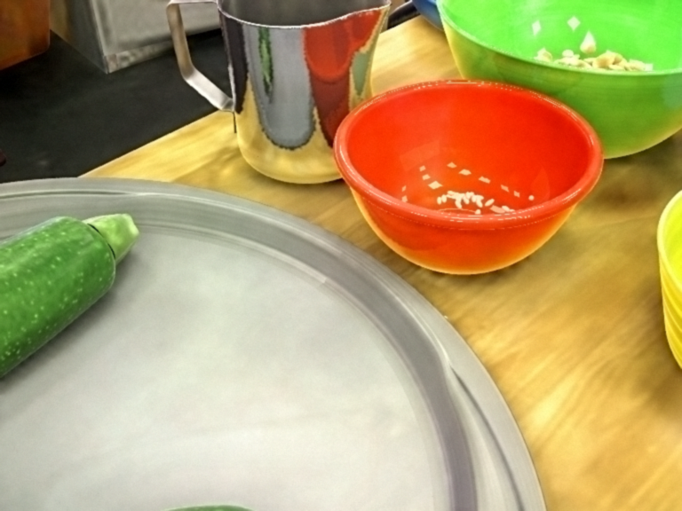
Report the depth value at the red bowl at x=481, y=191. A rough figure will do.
roughly 39 cm
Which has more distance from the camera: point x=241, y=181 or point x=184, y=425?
point x=241, y=181
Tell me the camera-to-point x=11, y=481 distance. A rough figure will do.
roughly 28 cm
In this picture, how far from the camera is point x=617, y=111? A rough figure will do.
roughly 37 cm
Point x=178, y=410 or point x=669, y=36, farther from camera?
point x=669, y=36
